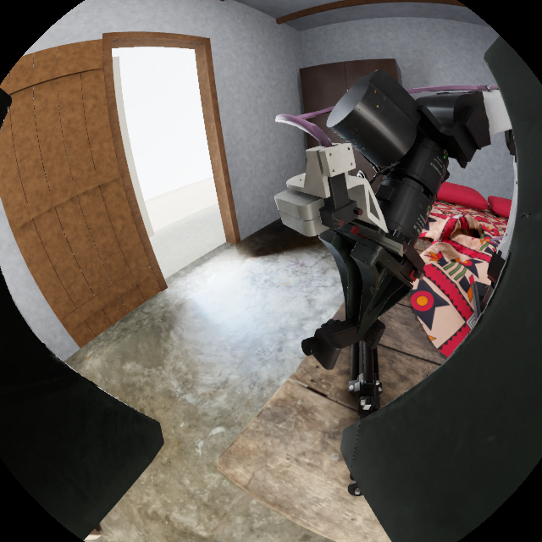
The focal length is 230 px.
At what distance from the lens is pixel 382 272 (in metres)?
0.17

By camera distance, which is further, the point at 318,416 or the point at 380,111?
the point at 318,416

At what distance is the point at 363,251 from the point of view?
155 mm

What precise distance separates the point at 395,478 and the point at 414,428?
0.02m

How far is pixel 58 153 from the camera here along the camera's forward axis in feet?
2.35

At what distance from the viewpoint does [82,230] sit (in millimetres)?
981

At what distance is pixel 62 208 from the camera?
0.84 meters

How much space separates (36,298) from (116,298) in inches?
22.32

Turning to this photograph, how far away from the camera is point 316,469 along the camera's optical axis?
0.22m

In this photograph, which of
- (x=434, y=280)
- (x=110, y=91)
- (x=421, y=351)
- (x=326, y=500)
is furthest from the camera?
(x=110, y=91)

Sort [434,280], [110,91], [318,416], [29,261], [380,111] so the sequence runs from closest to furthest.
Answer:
[380,111]
[318,416]
[434,280]
[29,261]
[110,91]

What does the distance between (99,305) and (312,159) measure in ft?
5.08

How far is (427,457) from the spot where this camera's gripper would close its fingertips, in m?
0.06

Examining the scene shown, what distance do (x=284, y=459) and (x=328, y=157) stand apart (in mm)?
349

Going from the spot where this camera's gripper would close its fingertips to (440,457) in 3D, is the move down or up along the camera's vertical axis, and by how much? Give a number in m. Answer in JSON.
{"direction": "up", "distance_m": 0.026}

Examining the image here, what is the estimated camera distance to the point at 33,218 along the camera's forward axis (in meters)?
0.71

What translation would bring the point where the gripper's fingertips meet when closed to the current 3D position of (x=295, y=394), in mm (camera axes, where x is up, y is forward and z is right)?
(-145, 266, 50)

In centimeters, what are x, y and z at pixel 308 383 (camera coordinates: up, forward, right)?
(-19.2, 35.2, 6.5)

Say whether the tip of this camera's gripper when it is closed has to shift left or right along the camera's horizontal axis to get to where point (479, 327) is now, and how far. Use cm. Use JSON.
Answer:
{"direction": "right", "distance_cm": 4.0}

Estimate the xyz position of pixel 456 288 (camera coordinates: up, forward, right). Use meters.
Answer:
(-0.045, 0.447, 0.477)

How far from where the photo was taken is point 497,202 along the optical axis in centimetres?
85.9

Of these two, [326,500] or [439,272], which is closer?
[326,500]

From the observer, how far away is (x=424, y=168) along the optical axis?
0.15 metres

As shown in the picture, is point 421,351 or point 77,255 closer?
point 421,351

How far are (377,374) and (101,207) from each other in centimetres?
148.8

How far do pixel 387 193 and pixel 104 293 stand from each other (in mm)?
1542

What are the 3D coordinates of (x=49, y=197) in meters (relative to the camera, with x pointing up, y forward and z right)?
(0.390, 0.748, -1.180)
